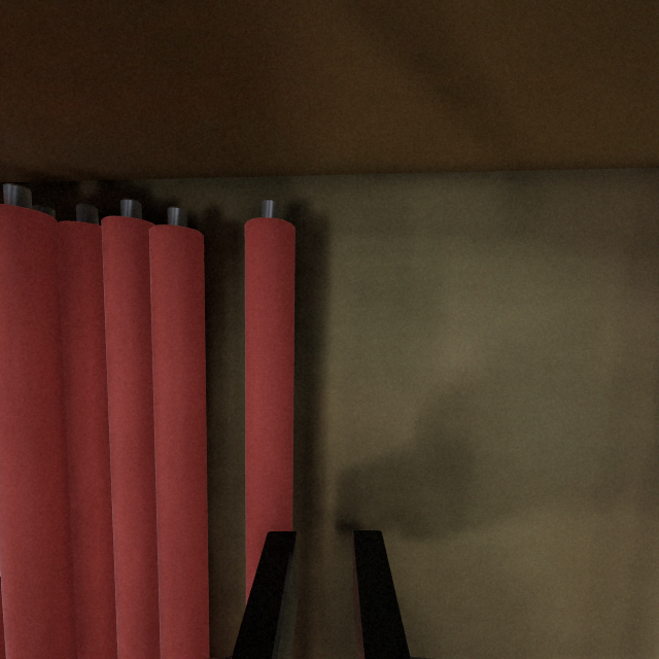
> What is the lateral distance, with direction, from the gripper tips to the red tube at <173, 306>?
left: 4.3 cm
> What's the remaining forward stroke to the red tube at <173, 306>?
0.5 cm
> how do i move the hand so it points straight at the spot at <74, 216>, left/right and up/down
left: 8.5 cm, up: 10.2 cm
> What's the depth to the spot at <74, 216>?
9.5 cm
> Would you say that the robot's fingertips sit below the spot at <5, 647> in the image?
no
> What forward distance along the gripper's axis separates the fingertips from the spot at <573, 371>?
1.0 cm
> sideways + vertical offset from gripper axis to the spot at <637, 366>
right: 9.3 cm, up: 5.4 cm
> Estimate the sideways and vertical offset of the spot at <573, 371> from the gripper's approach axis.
right: 7.5 cm, up: 5.2 cm
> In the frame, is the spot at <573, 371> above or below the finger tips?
above
